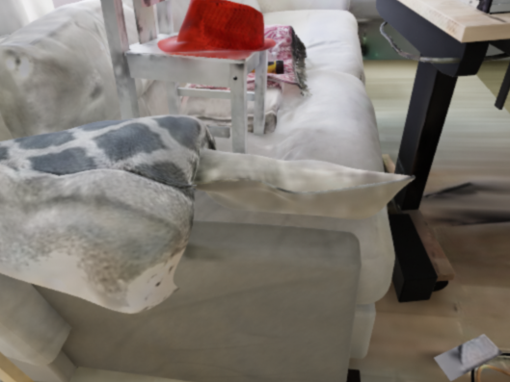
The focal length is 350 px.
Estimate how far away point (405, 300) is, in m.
1.069
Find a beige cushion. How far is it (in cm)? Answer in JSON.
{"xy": [365, 199], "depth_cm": 44.6}
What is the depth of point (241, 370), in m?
0.794
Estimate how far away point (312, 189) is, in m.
0.445
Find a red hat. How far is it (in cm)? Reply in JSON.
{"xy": [201, 23], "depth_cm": 70.0}
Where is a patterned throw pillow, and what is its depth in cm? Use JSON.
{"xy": [81, 210], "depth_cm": 39.2}
